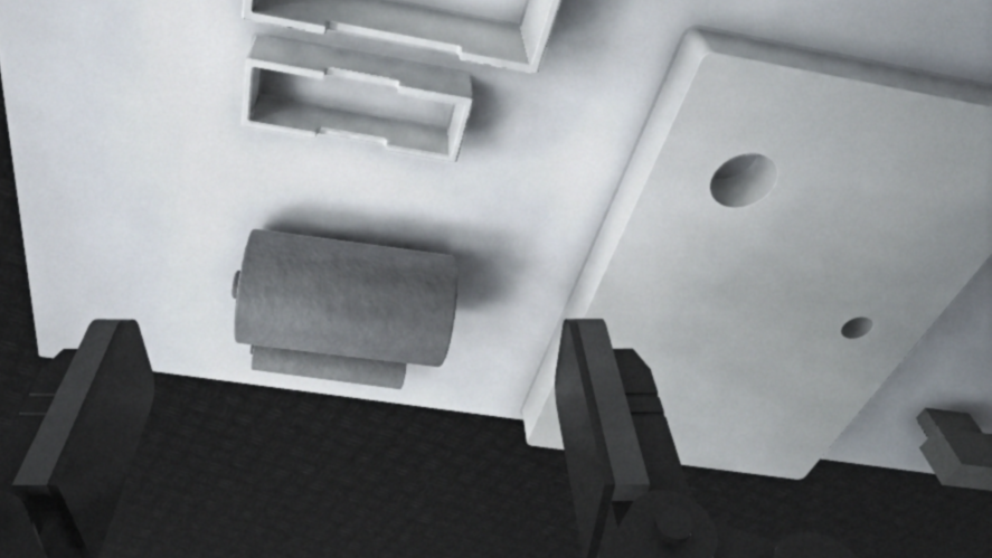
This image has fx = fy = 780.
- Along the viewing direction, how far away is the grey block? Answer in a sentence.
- It's roughly 26.1 centimetres from the lens.
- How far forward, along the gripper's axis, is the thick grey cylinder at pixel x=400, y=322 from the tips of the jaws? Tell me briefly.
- Still 4.4 centimetres.
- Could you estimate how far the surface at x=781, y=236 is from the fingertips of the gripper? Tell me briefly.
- Roughly 13.0 centimetres.
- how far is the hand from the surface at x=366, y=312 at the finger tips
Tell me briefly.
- approx 5.7 centimetres
